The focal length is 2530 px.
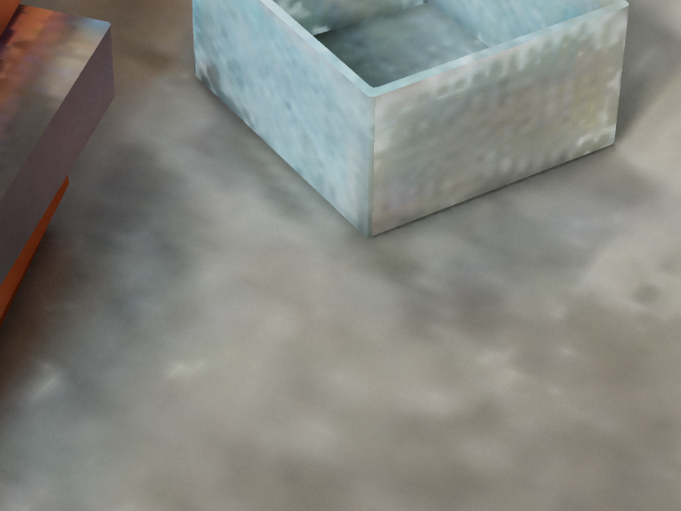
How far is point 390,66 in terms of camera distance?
0.455 metres

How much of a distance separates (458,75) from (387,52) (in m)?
0.048

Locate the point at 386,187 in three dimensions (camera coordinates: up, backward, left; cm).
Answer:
(1.1, -41.9, -0.8)

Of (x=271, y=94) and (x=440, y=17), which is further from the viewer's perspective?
(x=440, y=17)

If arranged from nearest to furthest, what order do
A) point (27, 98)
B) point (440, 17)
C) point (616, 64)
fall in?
point (27, 98)
point (616, 64)
point (440, 17)

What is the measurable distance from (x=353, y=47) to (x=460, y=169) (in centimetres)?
4.4

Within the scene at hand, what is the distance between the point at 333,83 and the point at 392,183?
0.066 feet

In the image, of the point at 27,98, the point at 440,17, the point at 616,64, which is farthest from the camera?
the point at 440,17

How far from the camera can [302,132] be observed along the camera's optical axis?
0.429m

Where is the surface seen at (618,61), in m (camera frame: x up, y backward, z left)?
(0.033, -0.431, -0.047)

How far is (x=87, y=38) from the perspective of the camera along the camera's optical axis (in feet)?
1.359

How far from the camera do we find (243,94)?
443 mm

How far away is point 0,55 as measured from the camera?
16.17 inches

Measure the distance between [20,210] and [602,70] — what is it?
104 millimetres

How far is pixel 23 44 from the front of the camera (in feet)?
1.355

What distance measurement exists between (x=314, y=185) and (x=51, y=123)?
5.4 centimetres

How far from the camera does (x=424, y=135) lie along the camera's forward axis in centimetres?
41.6

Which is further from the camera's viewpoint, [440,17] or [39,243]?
[440,17]

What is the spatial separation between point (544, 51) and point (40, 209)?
0.286 ft

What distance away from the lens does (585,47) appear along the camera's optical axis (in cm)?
42.4

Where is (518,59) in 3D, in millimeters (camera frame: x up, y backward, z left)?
(32, -417, -29)

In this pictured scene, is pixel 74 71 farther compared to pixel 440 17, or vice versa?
pixel 440 17

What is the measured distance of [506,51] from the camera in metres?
0.414
